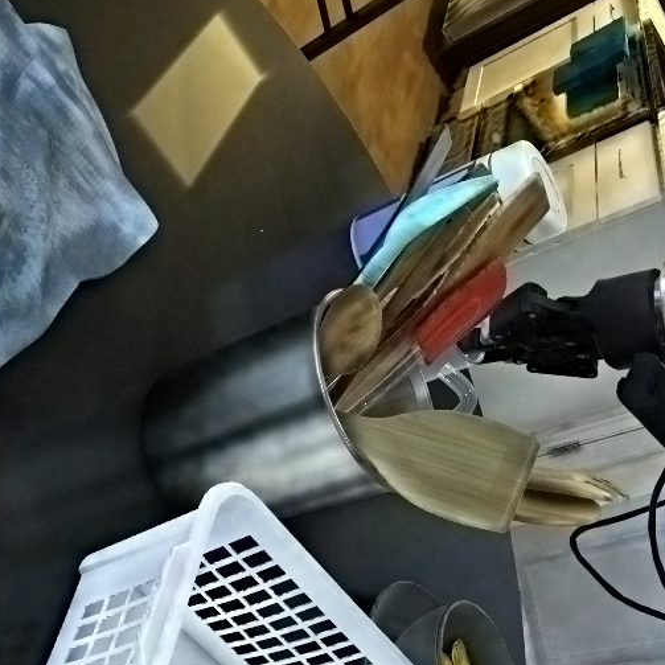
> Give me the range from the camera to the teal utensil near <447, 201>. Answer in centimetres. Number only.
55
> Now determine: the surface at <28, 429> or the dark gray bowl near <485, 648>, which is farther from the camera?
dark gray bowl near <485, 648>
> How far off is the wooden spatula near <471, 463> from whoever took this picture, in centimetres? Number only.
53
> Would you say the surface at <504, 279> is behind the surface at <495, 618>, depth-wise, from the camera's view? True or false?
False.
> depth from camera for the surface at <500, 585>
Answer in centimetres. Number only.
108
